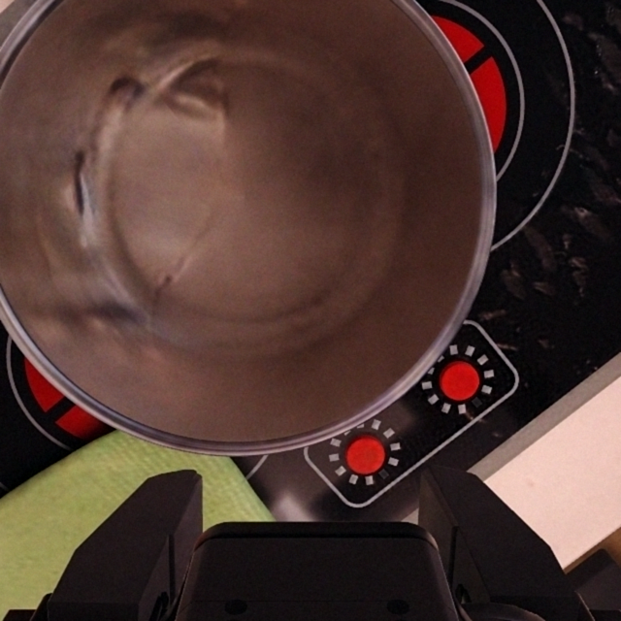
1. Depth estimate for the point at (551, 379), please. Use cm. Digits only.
22.1
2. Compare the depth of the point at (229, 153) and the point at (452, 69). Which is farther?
point at (229, 153)
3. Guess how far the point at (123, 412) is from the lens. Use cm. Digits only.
16.9
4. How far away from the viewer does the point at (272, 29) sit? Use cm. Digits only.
18.9
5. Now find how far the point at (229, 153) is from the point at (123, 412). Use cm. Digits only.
7.9
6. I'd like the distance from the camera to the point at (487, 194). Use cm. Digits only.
15.9
